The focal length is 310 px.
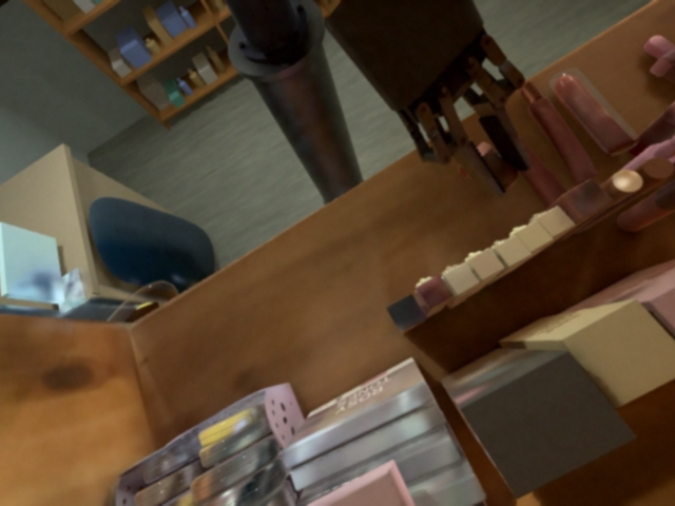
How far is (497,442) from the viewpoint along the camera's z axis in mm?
157

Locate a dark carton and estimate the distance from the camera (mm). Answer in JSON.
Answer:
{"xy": [543, 410], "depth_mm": 156}

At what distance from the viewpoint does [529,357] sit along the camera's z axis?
18.9cm

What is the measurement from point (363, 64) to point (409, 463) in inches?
11.06

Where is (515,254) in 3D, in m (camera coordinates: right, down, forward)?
(0.126, 0.001, 0.223)

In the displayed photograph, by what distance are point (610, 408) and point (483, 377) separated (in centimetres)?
6.4

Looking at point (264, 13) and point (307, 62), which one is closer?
point (264, 13)

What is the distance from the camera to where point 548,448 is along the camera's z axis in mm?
152

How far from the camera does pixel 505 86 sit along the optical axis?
0.254m

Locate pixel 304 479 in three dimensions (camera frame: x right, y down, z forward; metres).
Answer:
(-0.025, 0.167, 0.229)

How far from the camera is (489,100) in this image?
25.5cm

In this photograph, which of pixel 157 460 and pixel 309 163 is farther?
pixel 309 163

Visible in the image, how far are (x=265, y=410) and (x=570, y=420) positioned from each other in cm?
21.7

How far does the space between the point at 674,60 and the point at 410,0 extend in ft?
0.992

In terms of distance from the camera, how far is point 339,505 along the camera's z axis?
6.47 inches

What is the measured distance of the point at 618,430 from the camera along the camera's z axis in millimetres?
148

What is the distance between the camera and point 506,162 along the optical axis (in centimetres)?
29.7

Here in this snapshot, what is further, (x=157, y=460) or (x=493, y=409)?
(x=157, y=460)
